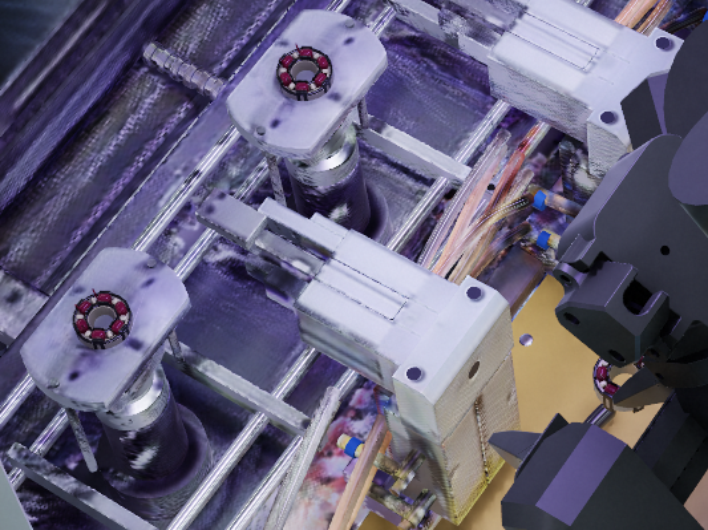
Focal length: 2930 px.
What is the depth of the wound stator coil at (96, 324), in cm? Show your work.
Physical size ≈ 2.8 cm
Endpoints: (80, 341), (123, 298)
Apparent size = √((123 - 80)² + (341 - 298)²) = 61 px
Distance = focal length × physical size / apparent size = 2930 × 2.8 / 61 = 134.5 cm
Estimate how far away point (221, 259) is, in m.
1.50
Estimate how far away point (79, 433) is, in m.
1.34
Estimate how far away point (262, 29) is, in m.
1.80
